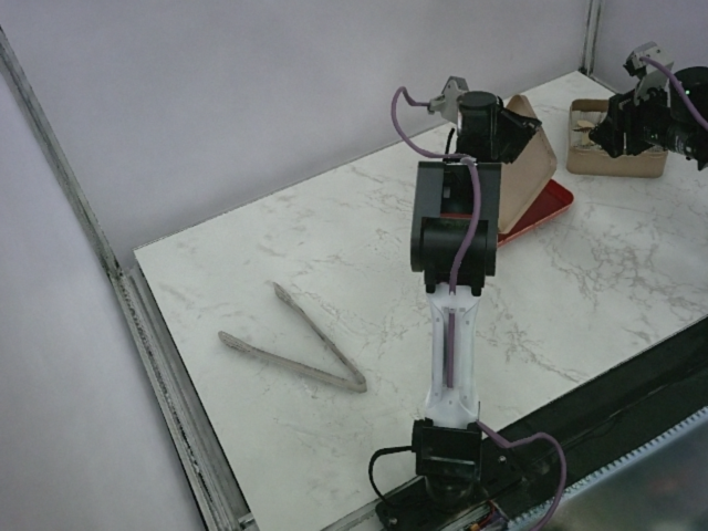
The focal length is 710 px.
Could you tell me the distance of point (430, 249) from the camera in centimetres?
75.8

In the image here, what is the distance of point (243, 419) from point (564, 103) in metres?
1.02

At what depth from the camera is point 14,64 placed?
1.10m

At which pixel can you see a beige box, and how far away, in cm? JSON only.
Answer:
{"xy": [606, 166], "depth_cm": 140.0}

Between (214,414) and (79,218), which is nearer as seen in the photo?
(214,414)

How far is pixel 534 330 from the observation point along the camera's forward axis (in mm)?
1164

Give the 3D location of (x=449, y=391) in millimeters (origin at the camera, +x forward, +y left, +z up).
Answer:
(834, -112, -147)

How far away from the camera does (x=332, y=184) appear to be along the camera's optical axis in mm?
1492

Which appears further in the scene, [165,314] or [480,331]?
[165,314]

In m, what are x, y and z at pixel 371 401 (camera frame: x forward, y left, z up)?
(1.101, -0.027, -0.210)

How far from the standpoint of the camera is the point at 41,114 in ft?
3.82

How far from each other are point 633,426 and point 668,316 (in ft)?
0.75

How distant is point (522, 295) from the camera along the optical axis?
4.000ft

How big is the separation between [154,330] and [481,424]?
0.69 meters

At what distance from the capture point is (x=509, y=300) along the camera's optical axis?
121.5 cm

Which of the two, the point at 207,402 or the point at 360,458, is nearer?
the point at 360,458

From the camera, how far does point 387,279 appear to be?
1.28 m

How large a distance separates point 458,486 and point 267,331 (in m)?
0.46
